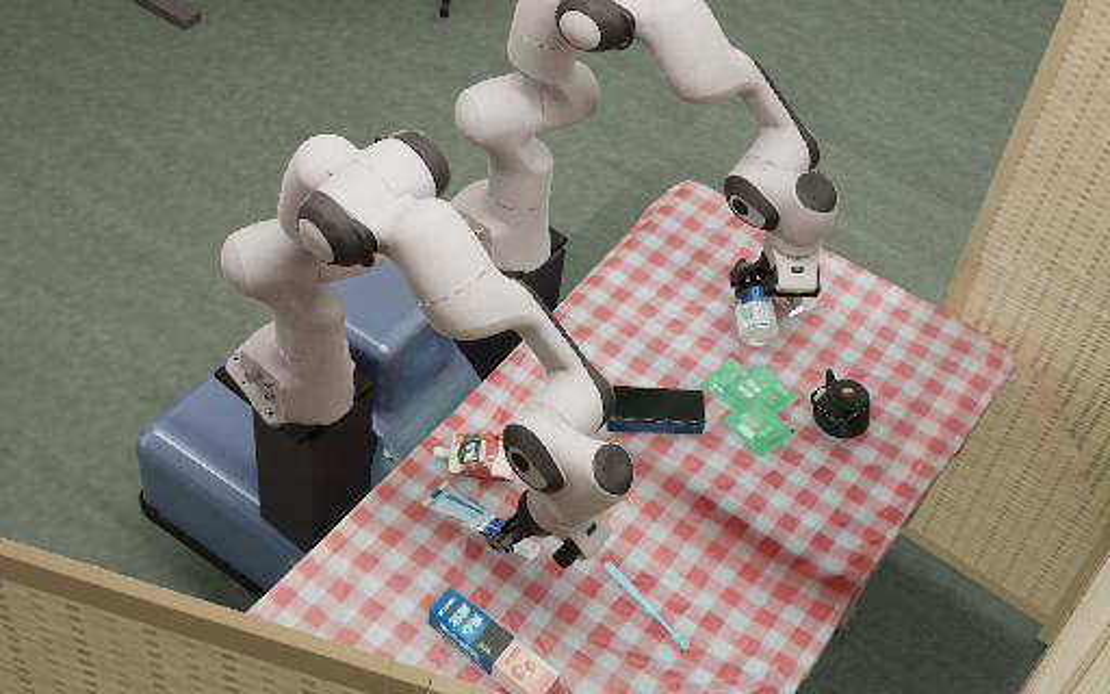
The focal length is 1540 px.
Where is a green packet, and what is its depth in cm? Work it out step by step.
Position in the image: (768, 387)
Edge pixels: (743, 376), (784, 409)
Size in the image = √((784 − 743)² + (409 − 376)²) = 53 px
Real size ≈ 9.1 cm
Distance from the camera = focal length × real size / size in the image = 1540 × 9.1 / 53 = 264.4 cm
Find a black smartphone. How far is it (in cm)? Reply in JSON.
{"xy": [640, 410], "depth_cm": 252.7}
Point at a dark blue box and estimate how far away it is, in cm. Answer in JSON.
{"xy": [616, 423], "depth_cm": 253.4}
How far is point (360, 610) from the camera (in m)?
2.278
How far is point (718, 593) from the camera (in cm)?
236.1
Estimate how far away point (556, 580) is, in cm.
234.7
